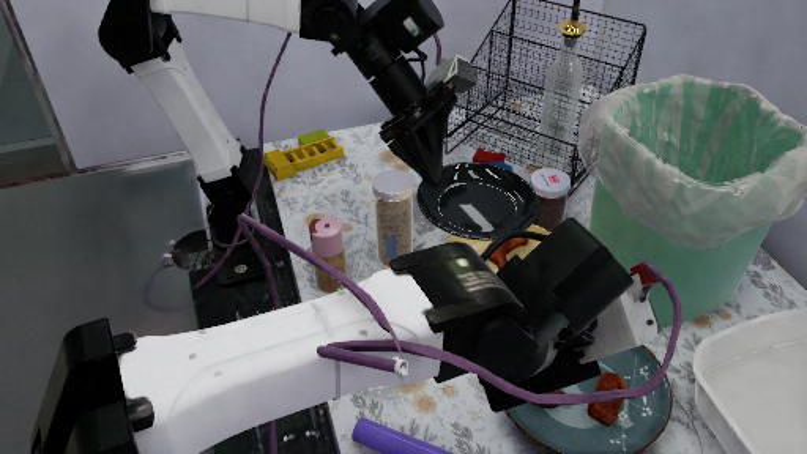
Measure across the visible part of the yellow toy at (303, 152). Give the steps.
Physical span ≈ 14.0 cm
Opposite edges: (267, 167), (335, 140)
Span in pixels = √((335 − 267)² + (167 − 140)²) = 73 px
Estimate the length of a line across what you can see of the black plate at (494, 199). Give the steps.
Physical span ≈ 15.1 cm
Opposite edges: (418, 201), (538, 201)
Span in pixels = 538 − 418 = 120 px
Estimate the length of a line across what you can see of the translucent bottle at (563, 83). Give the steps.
Physical span ≈ 16.2 cm
Opposite edges: (554, 136), (571, 39)
Span in pixels = √((571 − 554)² + (136 − 39)²) = 98 px
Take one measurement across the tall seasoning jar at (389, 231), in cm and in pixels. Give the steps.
Physical span ≈ 5.3 cm
Opposite edges: (376, 232), (412, 231)
Span in pixels = √((412 − 376)² + (232 − 231)²) = 36 px
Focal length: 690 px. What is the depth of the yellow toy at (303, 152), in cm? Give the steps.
Depth = focal length × physical span ÷ span in pixels = 690 × 14.0 ÷ 73 = 132.3 cm
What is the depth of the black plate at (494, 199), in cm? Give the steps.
Depth = focal length × physical span ÷ span in pixels = 690 × 15.1 ÷ 120 = 86.8 cm
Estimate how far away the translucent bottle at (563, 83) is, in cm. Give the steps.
Depth = focal length × physical span ÷ span in pixels = 690 × 16.2 ÷ 98 = 114.1 cm
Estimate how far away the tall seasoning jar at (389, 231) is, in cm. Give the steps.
Depth = focal length × physical span ÷ span in pixels = 690 × 5.3 ÷ 36 = 101.6 cm
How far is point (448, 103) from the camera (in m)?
0.92
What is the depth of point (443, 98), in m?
0.89
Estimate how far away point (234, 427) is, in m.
0.39
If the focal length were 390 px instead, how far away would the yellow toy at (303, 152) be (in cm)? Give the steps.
Depth = focal length × physical span ÷ span in pixels = 390 × 14.0 ÷ 73 = 74.8 cm
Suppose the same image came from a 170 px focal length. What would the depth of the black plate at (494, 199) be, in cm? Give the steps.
Depth = focal length × physical span ÷ span in pixels = 170 × 15.1 ÷ 120 = 21.4 cm
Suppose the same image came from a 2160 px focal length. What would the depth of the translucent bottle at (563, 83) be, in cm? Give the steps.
Depth = focal length × physical span ÷ span in pixels = 2160 × 16.2 ÷ 98 = 357.1 cm
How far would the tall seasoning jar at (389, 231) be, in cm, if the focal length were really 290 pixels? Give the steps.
Depth = focal length × physical span ÷ span in pixels = 290 × 5.3 ÷ 36 = 42.7 cm
